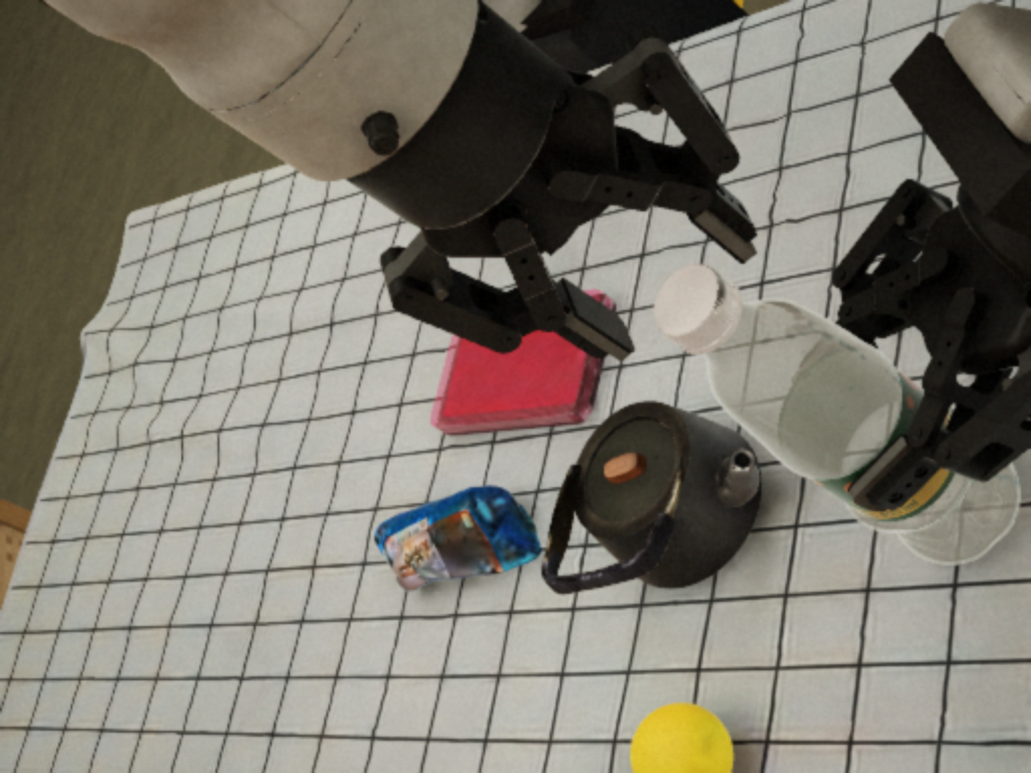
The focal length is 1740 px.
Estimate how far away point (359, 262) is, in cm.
126.8
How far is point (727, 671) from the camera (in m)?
0.892
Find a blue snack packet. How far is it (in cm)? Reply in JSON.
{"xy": [476, 548], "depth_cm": 102.0}
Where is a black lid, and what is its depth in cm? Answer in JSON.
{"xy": [637, 457], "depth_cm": 91.1}
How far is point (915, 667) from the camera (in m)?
0.822
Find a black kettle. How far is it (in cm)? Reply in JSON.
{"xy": [677, 526], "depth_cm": 89.8}
